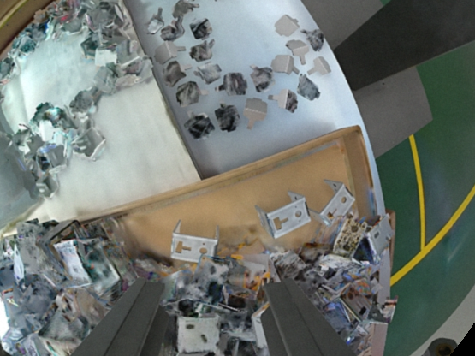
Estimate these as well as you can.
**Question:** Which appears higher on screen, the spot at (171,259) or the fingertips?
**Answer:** the spot at (171,259)

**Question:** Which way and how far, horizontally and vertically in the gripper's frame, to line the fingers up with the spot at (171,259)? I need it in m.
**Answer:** 0.040m to the left, then 0.032m down

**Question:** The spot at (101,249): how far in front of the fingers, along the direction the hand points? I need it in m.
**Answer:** 0.049m

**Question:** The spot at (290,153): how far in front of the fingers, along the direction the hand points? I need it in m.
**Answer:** 0.073m

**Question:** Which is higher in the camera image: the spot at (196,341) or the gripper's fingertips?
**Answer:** the gripper's fingertips

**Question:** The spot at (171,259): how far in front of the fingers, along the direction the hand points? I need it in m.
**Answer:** 0.101m

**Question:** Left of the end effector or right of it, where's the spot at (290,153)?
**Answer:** right

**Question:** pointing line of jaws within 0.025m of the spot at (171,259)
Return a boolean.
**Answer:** false

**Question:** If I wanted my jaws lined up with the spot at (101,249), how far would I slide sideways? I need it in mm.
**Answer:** 80mm to the left

